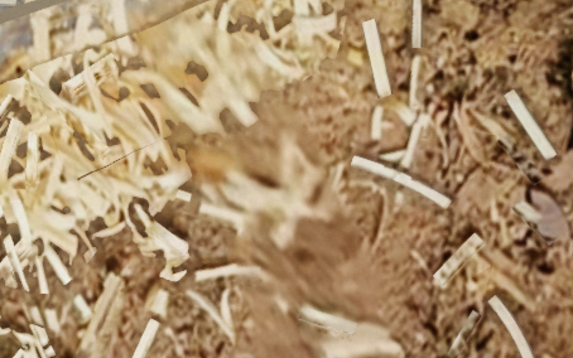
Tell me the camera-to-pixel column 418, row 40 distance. approx. 0.762 metres
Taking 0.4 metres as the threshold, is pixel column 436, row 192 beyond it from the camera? yes
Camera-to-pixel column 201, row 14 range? approx. 0.766 metres
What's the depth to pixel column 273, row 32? approx. 0.770 metres
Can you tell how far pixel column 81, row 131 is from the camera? approx. 0.772 metres
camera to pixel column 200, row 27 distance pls approx. 0.767 metres
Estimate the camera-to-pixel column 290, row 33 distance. approx. 0.769 metres
